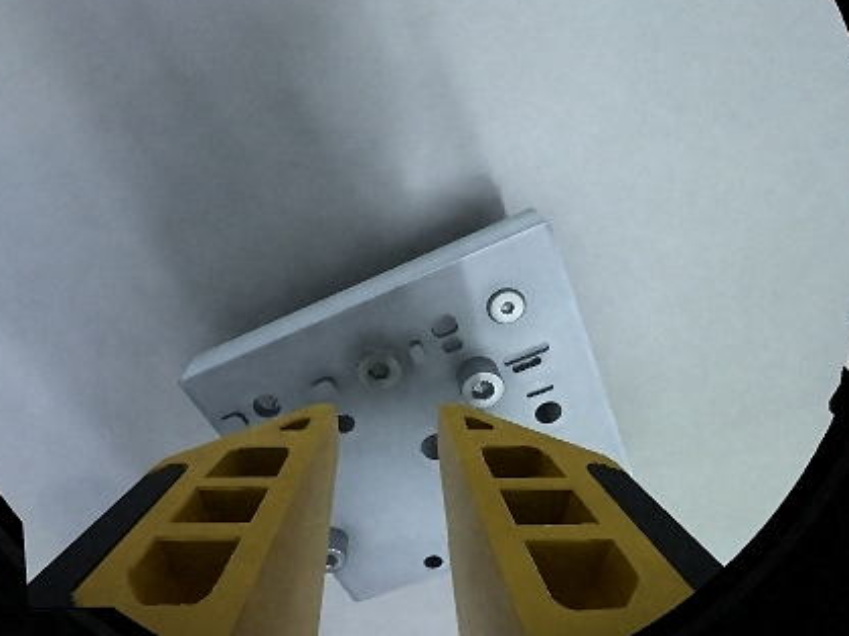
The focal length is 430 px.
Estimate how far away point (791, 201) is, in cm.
15.2
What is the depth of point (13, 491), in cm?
20.1
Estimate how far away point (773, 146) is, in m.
0.144
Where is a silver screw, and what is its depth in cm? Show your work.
Location: (497, 306)
Endpoints: (486, 305), (526, 305)
Size in pixels = 526 - 486 = 40 px
True size ≈ 1.1 cm
Depth = focal length · true size / size in pixels = 430 · 1.1 / 40 = 11.8 cm
